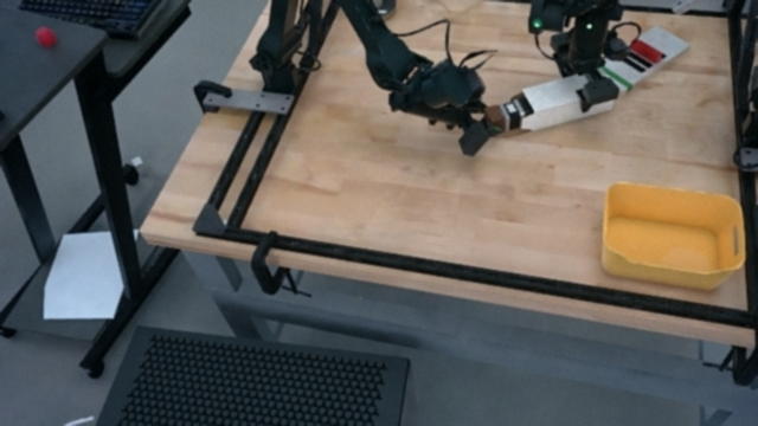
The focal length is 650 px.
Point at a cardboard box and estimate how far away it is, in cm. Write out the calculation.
Position in the image: (557, 94)
Edge pixels: (544, 82), (555, 124)
Apparent size = sqrt((555 - 544)**2 + (124 - 82)**2) = 43 px
True size ~ 8.1 cm
Depth = focal length * true size / apparent size = 650 * 8.1 / 43 = 122.4 cm
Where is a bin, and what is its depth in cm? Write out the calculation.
Position in the image: (682, 234)
Edge pixels: (667, 283), (680, 189)
Apparent size = sqrt((680 - 667)**2 + (283 - 189)**2) = 95 px
True size ~ 15.1 cm
Depth = focal length * true size / apparent size = 650 * 15.1 / 95 = 103.3 cm
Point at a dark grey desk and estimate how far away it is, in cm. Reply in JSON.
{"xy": [94, 62], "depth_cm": 135.1}
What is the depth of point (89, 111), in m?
1.407
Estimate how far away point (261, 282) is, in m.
1.121
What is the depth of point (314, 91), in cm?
136.8
